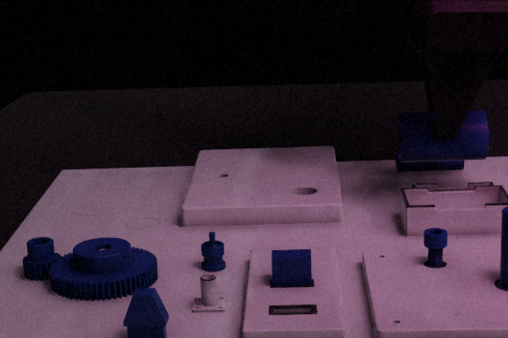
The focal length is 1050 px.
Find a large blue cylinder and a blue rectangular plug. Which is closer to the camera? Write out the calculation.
Large blue cylinder: pixel (416, 127), depth ≈ 70.6 cm
Blue rectangular plug: pixel (286, 266), depth ≈ 56.1 cm
Comparison: 56.1 < 70.6
Closer to the camera: blue rectangular plug
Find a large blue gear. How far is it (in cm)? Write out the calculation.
Pixel: (95, 278)
Edge pixels: (49, 274), (157, 264)
Size in the image = √((157 − 49)² + (274 − 264)²) = 108 px
Real size ≈ 6.1 cm
Distance = focal length × real size ÷ size in the image = 1050 × 6.1 ÷ 108 = 59.3 cm
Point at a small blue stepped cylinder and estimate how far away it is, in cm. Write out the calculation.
Pixel: (212, 256)
Edge pixels: (213, 231), (213, 271)
Size in the image = 271 − 231 = 40 px
Real size ≈ 2.3 cm
Distance = focal length × real size ÷ size in the image = 1050 × 2.3 ÷ 40 = 60.4 cm
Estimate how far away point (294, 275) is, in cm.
56.2
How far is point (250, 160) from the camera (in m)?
0.794
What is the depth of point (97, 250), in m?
0.597
